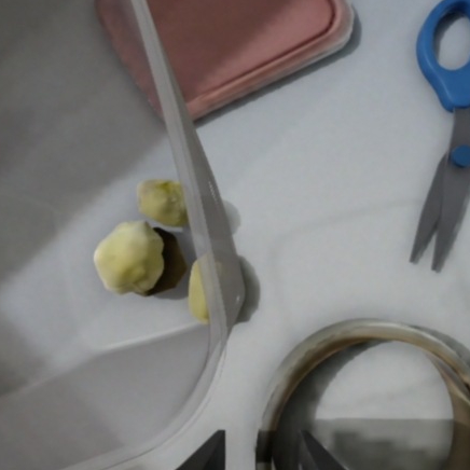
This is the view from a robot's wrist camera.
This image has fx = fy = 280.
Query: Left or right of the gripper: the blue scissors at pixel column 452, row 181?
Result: That's right.
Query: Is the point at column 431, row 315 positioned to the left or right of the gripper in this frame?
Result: From what I can see, right.
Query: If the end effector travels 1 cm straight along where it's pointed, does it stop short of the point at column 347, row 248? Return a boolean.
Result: true
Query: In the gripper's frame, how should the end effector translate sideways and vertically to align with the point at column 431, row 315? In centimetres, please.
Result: Go 7.5 cm right and 4.2 cm up.
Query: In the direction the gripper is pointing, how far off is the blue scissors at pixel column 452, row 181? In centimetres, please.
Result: 2.7 cm ahead.
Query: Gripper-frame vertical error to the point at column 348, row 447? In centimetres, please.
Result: It's 1.1 cm down in the gripper's frame.
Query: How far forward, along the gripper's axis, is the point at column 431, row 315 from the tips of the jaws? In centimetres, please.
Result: Around 2.3 cm forward.
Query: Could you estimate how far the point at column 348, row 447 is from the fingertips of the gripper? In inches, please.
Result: About 1.6 in straight-line.
